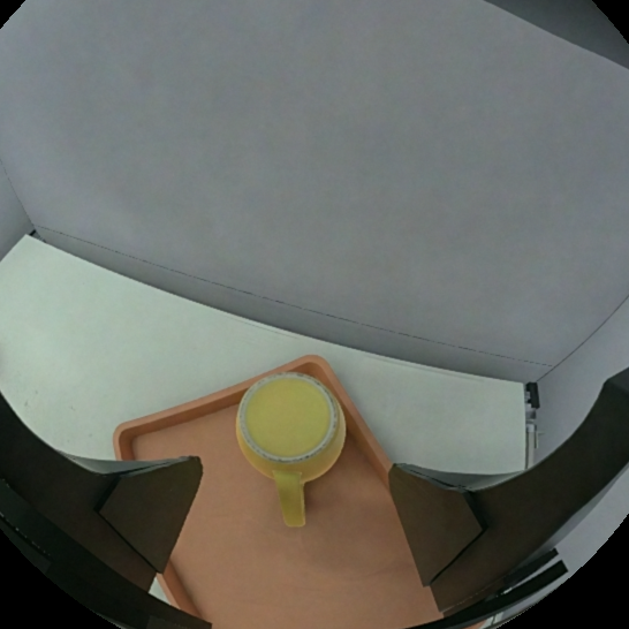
- Cam view up-or-down from the tool axis for the spot at (433, 128): up
- fingertip plane to the yellow mug at (290, 451) (m): 0.023
- the spot at (358, 28) fingertip range (m): 0.248
- Euclidean distance to the spot at (377, 280) from fingertips (m): 0.205
